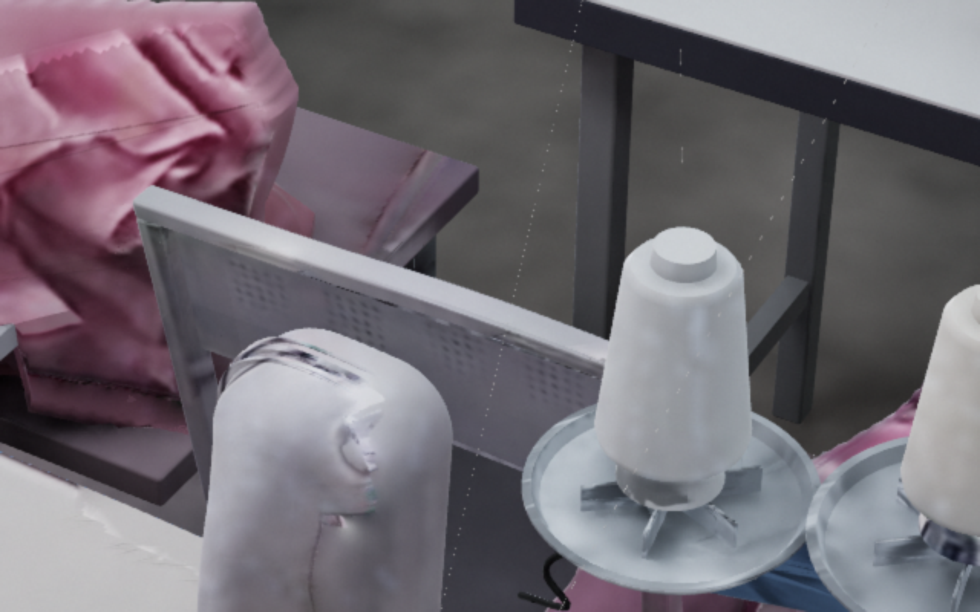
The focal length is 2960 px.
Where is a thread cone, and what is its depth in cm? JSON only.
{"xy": [668, 331], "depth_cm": 121.3}
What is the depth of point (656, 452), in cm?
124.4
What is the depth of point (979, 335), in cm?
117.6
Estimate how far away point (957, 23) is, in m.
2.152
